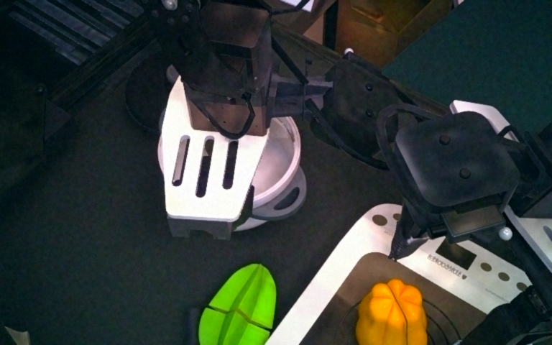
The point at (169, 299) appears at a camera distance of 52.1 centimetres.
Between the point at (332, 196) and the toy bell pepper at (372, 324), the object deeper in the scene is the point at (332, 196).
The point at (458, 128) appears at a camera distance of 31.2 centimetres.
